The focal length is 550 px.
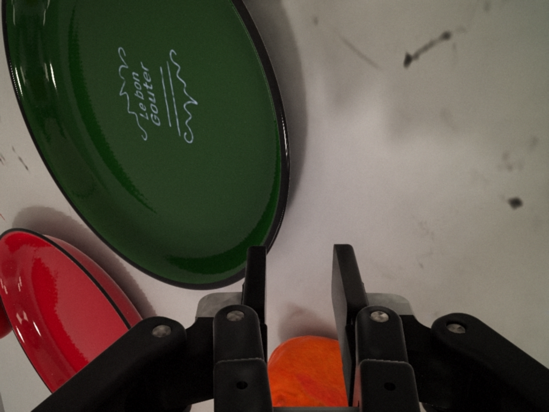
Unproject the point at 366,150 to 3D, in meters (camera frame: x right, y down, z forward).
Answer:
(0.043, -0.026, 0.254)

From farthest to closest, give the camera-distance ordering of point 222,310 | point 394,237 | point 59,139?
point 59,139 → point 394,237 → point 222,310

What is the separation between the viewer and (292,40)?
254 millimetres

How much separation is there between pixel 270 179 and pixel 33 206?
296 millimetres

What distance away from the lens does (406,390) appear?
4.47 inches

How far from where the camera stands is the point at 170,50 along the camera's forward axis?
300 mm

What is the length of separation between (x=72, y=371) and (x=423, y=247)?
1.548 ft

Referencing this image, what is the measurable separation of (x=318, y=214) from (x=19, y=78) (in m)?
0.226

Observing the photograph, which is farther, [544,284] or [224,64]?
[224,64]

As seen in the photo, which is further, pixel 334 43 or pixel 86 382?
pixel 334 43

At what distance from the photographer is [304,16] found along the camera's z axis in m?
0.245

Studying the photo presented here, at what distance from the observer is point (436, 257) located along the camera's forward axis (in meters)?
0.255

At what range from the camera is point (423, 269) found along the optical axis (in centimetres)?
26.2

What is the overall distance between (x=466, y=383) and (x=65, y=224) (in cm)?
40.4

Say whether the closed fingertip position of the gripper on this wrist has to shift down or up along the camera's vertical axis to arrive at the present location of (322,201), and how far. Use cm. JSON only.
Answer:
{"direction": "up", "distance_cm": 2.4}

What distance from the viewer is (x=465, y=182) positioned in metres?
0.231

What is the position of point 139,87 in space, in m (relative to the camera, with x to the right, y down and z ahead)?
(-0.081, -0.071, 0.329)

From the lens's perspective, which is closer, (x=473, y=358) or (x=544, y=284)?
(x=473, y=358)

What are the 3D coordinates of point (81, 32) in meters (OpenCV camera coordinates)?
(-0.121, -0.109, 0.342)

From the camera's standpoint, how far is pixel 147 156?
1.156 ft

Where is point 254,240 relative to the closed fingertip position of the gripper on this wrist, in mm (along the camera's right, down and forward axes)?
(-20, -3, 114)

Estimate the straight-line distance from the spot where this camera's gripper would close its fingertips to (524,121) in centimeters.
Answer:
10.2

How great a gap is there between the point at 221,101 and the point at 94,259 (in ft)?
0.775

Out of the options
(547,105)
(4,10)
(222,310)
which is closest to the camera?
(222,310)

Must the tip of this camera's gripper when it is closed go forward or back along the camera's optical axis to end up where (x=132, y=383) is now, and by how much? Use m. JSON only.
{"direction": "back", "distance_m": 0.064}

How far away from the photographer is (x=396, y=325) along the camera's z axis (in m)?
0.140

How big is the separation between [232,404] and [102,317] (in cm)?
40.8
